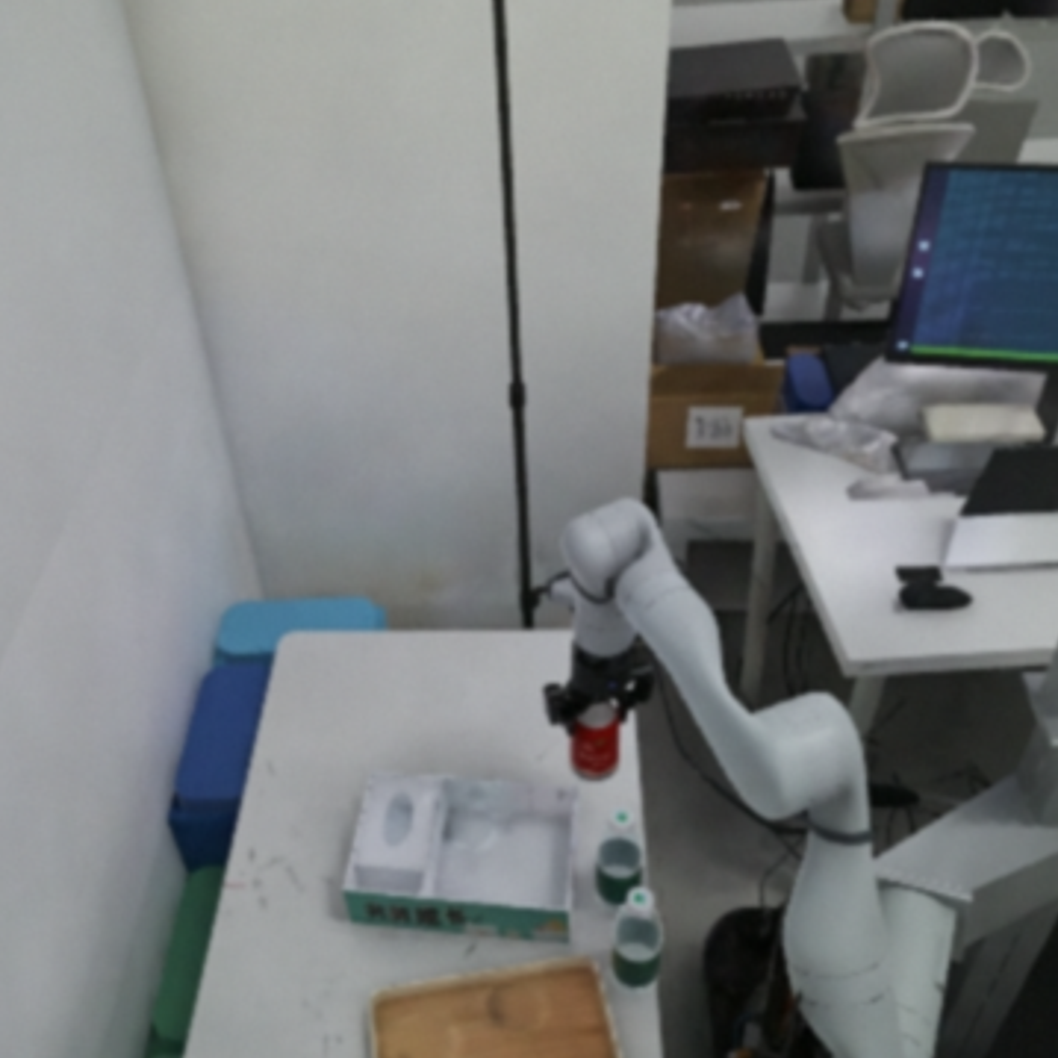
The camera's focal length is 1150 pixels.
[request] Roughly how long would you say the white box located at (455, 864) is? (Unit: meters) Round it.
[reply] 0.3
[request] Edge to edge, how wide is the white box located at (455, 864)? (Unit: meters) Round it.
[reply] 0.2
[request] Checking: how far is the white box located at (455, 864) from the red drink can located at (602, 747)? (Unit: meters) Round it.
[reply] 0.3
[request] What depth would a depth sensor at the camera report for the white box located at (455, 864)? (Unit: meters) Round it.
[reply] 1.6
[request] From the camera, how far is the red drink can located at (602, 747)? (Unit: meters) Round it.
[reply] 1.5
